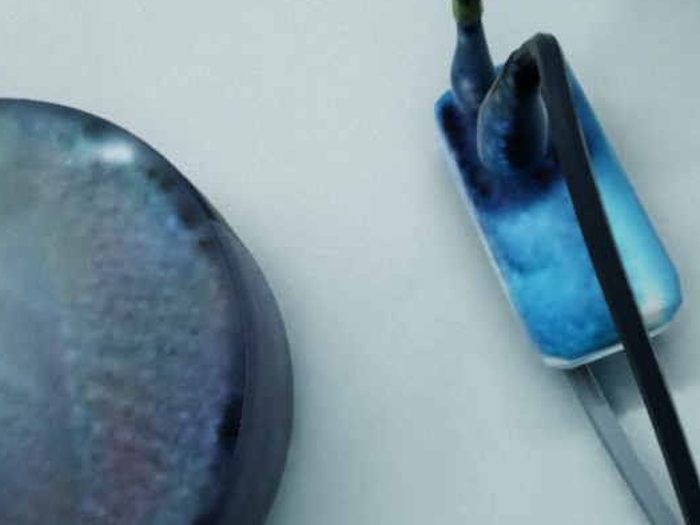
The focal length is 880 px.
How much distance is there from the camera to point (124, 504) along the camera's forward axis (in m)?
0.157

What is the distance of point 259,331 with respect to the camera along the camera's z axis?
171 millimetres

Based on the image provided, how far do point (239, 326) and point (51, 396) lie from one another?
38 mm

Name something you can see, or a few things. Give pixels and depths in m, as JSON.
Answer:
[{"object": "grey cable", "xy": [585, 384], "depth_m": 0.186}]

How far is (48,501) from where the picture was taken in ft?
0.519

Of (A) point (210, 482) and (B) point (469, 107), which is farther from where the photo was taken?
(B) point (469, 107)

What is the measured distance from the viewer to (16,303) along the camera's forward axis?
6.69 inches

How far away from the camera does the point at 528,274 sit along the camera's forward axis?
177 mm

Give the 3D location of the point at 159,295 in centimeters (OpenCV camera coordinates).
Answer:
(-3.6, 0.6, 16.7)

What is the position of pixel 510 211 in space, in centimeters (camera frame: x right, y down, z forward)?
(3.3, -1.0, 18.0)

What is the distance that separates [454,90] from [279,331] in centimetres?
6.3

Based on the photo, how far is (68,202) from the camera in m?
0.175

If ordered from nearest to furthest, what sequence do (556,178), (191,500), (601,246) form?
(601,246) → (191,500) → (556,178)

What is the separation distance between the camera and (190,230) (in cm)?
16.9

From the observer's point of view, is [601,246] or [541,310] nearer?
[601,246]

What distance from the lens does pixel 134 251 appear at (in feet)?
0.558

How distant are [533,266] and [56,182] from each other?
9.8 cm

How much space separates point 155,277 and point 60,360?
0.94 inches
